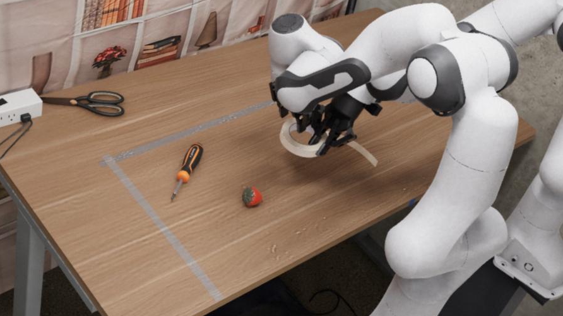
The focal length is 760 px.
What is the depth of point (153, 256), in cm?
162.8
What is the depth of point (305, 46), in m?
1.594
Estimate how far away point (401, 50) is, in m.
1.359
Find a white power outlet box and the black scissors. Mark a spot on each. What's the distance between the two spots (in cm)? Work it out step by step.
White power outlet box: at (16, 103), depth ≈ 180.5 cm
Black scissors: at (73, 101), depth ≈ 191.7 cm
Offset across the image ≈ 10.1 cm
Depth offset = 191.7 − 180.5 = 11.2 cm
Distance = √(offset across the image² + depth offset²) = √(10.1² + 11.2²) = 15.1 cm
